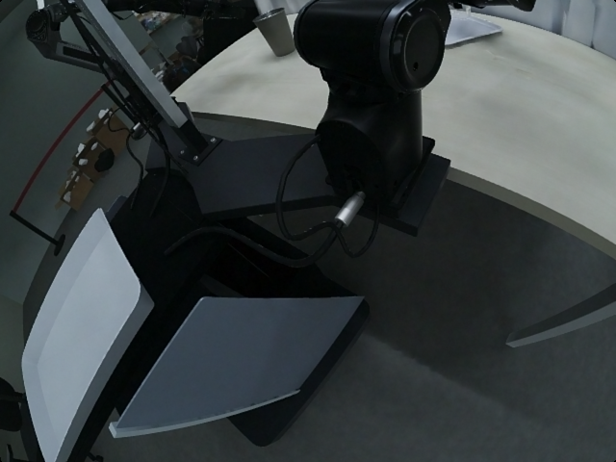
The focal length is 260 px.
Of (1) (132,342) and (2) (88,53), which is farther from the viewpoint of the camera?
(2) (88,53)

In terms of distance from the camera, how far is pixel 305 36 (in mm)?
151

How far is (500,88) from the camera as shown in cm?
31.0

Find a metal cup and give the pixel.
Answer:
[269,25]

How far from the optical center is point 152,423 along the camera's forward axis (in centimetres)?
27.5

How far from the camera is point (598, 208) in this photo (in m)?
0.18

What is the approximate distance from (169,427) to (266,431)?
0.55 metres

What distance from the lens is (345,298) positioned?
0.69 m

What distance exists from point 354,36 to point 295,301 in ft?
1.37

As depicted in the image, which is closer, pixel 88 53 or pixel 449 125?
pixel 449 125

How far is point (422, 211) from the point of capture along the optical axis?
0.23m

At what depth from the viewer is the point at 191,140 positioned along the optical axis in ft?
1.18

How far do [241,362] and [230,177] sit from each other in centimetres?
30.3

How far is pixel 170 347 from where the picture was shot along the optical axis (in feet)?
0.86

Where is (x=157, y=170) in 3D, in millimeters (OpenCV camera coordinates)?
(-283, -113, 433)

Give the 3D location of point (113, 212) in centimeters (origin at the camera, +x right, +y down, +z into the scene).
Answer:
(-43.0, -4.1, 47.3)

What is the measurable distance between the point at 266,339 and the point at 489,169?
431 millimetres

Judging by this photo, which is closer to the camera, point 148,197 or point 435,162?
point 435,162
